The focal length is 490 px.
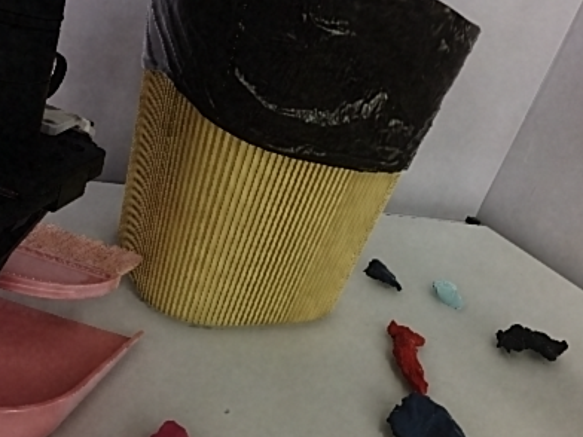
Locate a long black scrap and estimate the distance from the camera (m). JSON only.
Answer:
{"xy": [525, 341], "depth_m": 0.555}

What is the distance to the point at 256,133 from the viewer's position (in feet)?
1.153

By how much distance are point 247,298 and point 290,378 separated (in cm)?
7.6

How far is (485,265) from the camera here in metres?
0.800

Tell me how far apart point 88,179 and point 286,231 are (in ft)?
0.555

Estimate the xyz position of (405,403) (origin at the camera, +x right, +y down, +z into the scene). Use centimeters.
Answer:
(9.0, 14.4, 37.4)

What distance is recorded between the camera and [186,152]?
1.229 ft

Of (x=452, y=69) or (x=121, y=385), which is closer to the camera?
(x=121, y=385)

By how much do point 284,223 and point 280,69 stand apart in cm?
12.5

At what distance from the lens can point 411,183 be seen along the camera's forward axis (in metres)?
0.941

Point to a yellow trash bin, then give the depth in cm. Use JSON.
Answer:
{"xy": [204, 193], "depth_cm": 37.7}

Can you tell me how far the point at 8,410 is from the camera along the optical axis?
269 mm

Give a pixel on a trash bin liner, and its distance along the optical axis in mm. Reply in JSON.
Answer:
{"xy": [369, 79], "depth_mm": 349}

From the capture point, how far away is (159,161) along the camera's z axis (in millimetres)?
402

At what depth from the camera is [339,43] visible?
324 mm

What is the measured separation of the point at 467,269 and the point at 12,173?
66.7 cm

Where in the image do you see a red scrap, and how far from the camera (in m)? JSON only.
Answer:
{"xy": [414, 370], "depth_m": 0.432}

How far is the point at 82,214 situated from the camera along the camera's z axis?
542mm

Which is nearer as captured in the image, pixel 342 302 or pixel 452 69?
pixel 452 69

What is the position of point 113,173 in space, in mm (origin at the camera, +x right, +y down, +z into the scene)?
(-218, -58, 673)
